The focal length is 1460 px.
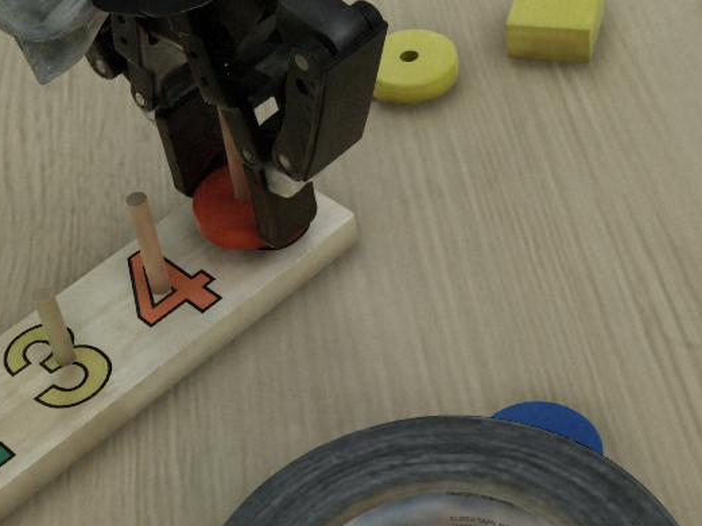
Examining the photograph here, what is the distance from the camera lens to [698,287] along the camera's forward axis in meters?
0.478

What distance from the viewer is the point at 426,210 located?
51.9 centimetres

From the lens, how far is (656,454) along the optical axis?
0.433 metres

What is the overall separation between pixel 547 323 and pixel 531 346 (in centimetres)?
1.1

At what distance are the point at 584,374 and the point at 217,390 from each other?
117mm

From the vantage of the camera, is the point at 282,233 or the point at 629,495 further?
the point at 282,233

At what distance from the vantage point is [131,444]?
0.459 meters

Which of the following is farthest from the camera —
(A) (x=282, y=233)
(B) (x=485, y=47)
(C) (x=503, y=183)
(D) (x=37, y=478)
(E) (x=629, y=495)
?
(B) (x=485, y=47)

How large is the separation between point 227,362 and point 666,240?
0.501 ft

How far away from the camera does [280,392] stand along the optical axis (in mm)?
467

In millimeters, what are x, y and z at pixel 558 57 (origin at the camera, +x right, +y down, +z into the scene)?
(80, -79, 567)

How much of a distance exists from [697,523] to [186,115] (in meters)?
0.209

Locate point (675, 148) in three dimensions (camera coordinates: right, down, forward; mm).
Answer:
(116, -41, 526)

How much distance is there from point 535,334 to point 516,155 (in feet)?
0.289

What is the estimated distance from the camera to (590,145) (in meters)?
0.533

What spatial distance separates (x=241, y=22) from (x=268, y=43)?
0.036 meters

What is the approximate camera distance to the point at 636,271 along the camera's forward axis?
486mm

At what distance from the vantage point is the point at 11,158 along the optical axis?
57.0cm

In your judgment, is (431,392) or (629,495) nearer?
(629,495)

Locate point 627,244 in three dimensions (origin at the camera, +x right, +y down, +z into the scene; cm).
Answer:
(9.3, -0.6, 49.6)

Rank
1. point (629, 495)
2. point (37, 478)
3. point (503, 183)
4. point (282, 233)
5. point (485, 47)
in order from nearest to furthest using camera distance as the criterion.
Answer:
point (629, 495) → point (37, 478) → point (282, 233) → point (503, 183) → point (485, 47)

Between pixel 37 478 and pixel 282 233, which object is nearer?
pixel 37 478

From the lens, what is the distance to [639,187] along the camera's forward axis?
0.514 metres
